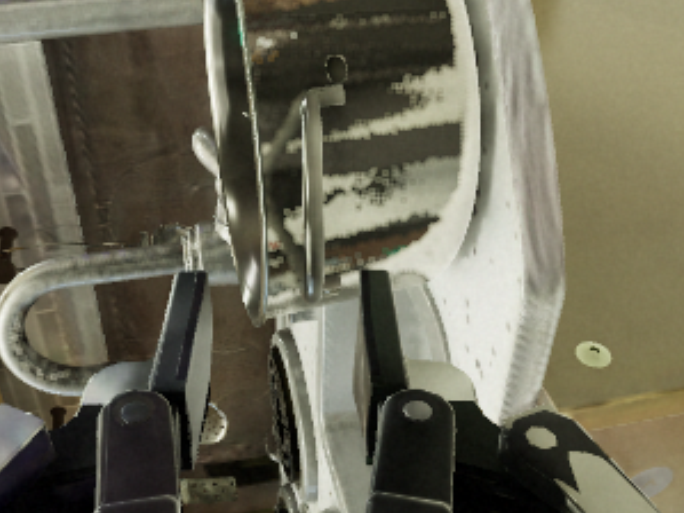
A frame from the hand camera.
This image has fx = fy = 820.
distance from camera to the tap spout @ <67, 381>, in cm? 50.4 centimetres.
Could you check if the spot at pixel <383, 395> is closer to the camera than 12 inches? Yes.
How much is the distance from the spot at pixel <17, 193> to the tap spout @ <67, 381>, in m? 0.143 metres.
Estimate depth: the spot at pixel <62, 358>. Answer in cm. 66.1 centimetres.
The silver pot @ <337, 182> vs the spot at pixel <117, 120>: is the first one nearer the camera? Yes.
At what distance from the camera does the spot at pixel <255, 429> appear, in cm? 81.3 centimetres.
